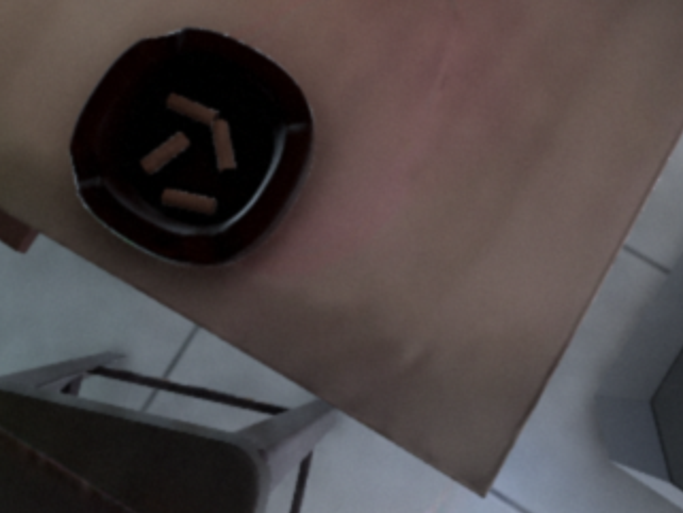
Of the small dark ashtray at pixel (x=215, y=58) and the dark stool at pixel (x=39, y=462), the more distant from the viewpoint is the dark stool.
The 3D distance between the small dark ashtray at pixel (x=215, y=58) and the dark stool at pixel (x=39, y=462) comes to 43.6 cm.
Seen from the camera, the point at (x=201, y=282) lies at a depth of 33.4 cm.
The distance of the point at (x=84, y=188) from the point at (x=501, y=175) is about 18.8 cm.
